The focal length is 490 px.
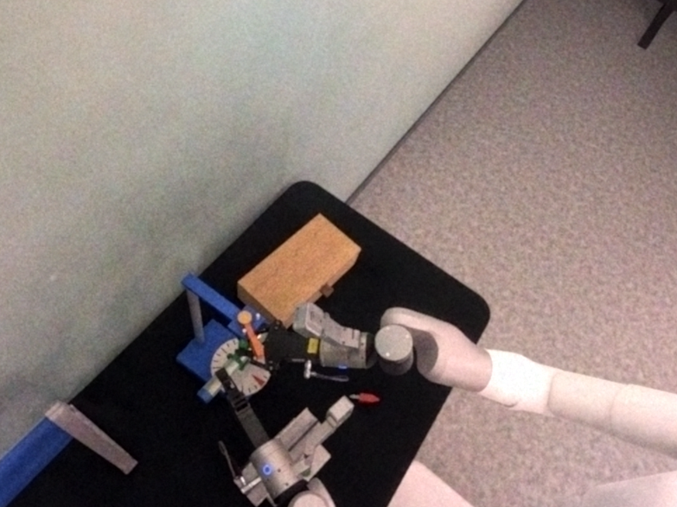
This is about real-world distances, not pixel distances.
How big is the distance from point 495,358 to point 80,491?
0.751m

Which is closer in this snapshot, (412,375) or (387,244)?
(412,375)

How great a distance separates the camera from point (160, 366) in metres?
0.988

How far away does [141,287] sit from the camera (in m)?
0.919

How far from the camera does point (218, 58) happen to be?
692mm

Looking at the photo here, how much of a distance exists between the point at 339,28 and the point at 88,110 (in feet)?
1.946

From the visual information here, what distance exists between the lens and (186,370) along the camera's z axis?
993 mm

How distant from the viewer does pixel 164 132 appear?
690 mm

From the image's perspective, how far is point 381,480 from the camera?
95.9 cm

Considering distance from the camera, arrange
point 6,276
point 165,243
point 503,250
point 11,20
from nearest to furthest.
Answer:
point 11,20, point 6,276, point 165,243, point 503,250

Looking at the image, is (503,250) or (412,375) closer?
(412,375)

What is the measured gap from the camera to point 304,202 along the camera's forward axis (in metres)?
1.248

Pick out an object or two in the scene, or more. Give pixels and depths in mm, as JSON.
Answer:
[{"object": "stand", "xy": [210, 340], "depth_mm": 1010}]

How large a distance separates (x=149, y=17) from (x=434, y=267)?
868 mm

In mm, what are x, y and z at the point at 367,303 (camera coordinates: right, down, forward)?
(67, 117, 1141)

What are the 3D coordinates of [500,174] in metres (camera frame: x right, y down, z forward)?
(0.814, -0.394, 2.457)

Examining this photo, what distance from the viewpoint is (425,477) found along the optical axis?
1.451 meters

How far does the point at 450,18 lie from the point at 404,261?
1031 mm
